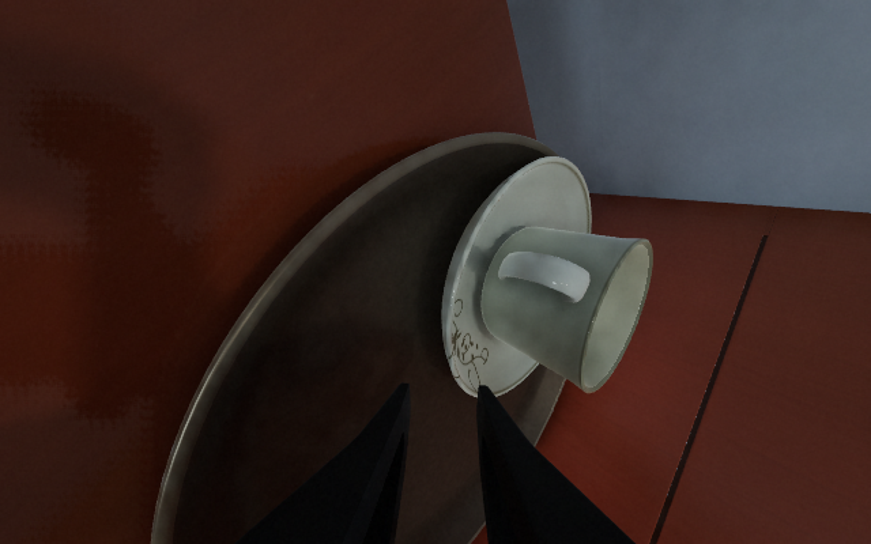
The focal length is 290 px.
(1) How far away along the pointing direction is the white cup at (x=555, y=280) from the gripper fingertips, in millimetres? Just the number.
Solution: 10
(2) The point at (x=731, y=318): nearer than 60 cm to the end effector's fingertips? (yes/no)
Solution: Yes.
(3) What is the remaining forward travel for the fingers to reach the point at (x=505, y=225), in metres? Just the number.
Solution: 0.075
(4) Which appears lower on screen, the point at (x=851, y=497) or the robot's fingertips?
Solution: The point at (x=851, y=497).
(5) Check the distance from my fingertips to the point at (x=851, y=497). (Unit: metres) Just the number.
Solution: 0.277
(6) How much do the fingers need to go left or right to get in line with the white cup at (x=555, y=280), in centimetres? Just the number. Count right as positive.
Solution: 3.6
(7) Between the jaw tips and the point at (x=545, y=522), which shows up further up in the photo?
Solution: The jaw tips.
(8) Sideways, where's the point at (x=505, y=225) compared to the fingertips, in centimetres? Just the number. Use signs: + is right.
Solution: 3.2
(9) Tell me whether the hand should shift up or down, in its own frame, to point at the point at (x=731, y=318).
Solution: down
